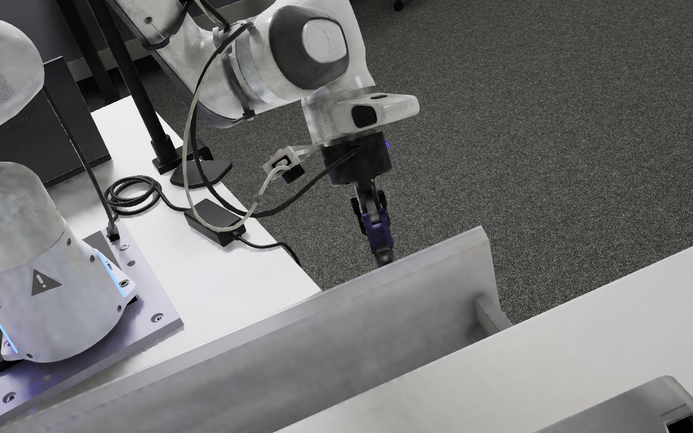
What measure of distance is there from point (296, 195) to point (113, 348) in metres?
0.36

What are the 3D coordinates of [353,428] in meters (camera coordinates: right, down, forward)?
(0.006, 0.168, 0.573)

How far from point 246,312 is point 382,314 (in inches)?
8.60

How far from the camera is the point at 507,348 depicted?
1.970ft

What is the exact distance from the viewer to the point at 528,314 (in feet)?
6.02

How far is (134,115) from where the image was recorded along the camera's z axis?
5.032 feet

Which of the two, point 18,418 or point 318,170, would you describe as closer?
point 18,418

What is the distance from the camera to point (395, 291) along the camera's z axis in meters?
0.80

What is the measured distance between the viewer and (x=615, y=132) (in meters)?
2.37

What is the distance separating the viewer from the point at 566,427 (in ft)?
0.78

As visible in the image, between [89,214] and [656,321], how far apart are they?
0.96 metres

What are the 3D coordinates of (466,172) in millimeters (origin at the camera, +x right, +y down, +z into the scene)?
(397, -144, 2398)

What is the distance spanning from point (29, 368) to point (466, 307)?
56.3 cm

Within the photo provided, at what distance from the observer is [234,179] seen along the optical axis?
2729 mm

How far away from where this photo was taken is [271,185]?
2.63 meters

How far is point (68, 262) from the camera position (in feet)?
2.88

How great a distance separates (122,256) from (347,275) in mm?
1101

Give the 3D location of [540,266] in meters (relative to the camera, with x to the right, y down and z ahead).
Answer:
(0.525, 0.137, 1.963)

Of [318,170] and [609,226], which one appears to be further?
[318,170]

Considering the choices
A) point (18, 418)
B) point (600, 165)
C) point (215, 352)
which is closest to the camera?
point (215, 352)

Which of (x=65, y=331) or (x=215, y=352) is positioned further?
(x=65, y=331)

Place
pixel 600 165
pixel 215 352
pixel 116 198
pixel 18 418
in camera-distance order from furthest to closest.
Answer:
pixel 600 165
pixel 116 198
pixel 18 418
pixel 215 352

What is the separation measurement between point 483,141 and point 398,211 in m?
0.45
